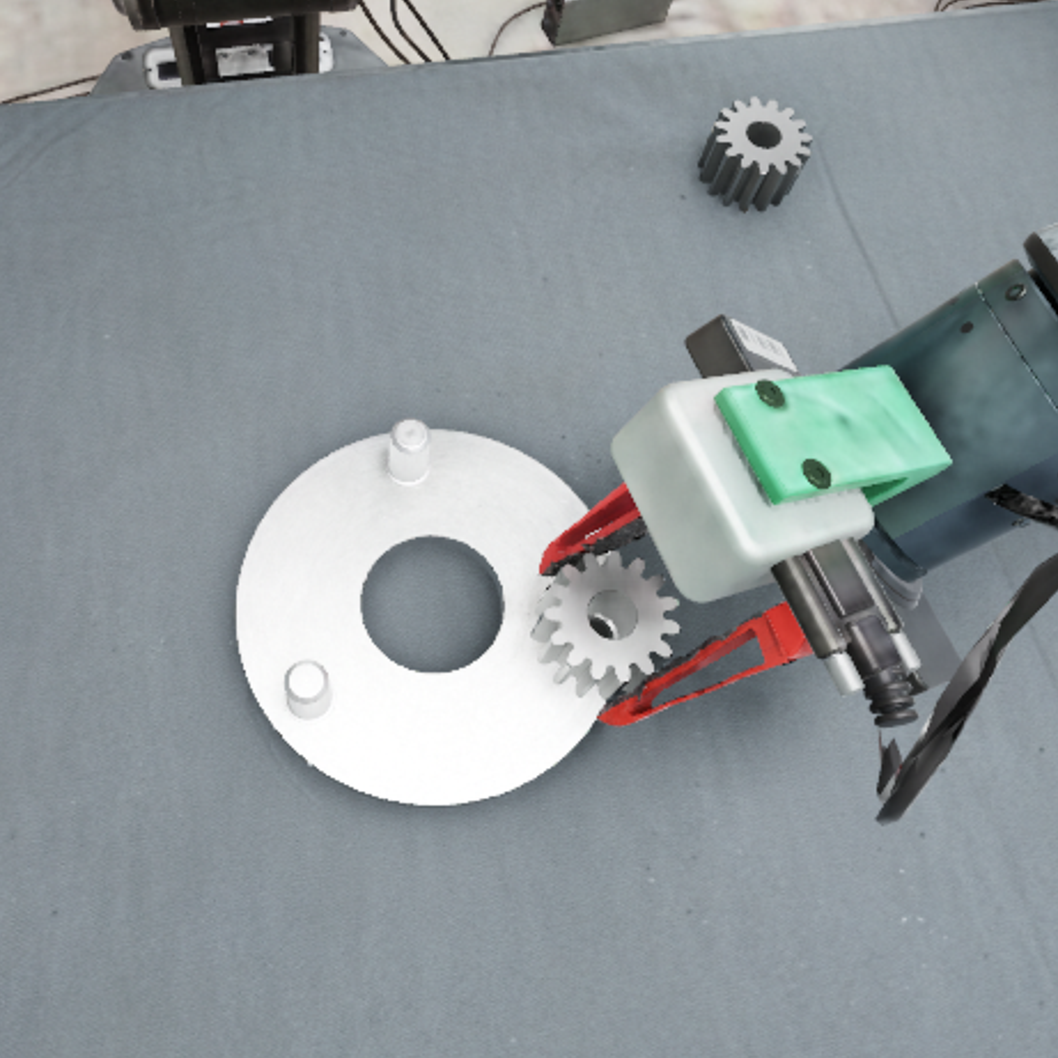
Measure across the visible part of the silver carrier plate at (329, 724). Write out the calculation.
Physical size ≈ 13.1 cm
Edge pixels: (400, 420), (432, 807)
Apparent size = sqrt((432 - 400)^2 + (807 - 420)^2) = 388 px
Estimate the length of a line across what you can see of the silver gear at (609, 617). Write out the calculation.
Physical size ≈ 4.4 cm
Edge pixels: (555, 662), (662, 574)
Apparent size = sqrt((662 - 555)^2 + (662 - 574)^2) = 139 px
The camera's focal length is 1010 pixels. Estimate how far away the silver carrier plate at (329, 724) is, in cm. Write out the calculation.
Depth = focal length * physical size / apparent size = 1010 * 13.1 / 388 = 34.1 cm
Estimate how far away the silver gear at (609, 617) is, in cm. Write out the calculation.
Depth = focal length * physical size / apparent size = 1010 * 4.4 / 139 = 32.0 cm
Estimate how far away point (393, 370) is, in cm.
40.3
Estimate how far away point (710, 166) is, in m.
0.441
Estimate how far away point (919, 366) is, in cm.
23.9
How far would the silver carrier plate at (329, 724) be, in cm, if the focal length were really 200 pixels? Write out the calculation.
Depth = focal length * physical size / apparent size = 200 * 13.1 / 388 = 6.8 cm
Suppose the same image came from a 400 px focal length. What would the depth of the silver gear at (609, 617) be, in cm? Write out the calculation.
Depth = focal length * physical size / apparent size = 400 * 4.4 / 139 = 12.7 cm
